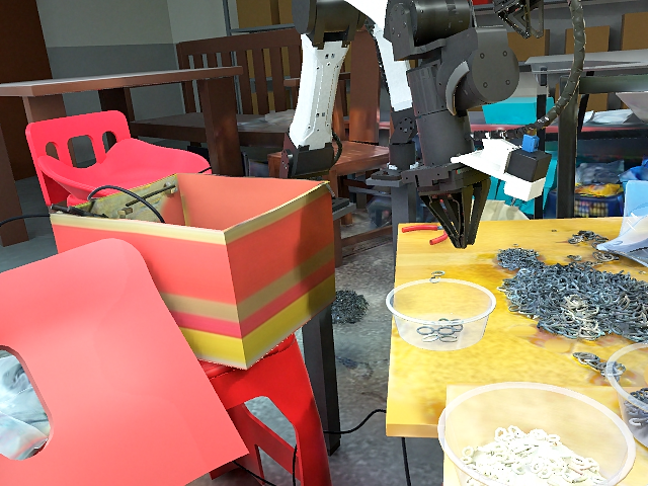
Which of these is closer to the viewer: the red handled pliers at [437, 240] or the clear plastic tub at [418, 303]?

the clear plastic tub

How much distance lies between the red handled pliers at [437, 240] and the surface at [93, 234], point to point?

511 mm

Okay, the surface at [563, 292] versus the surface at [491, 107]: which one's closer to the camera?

the surface at [563, 292]

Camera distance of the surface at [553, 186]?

2162 mm

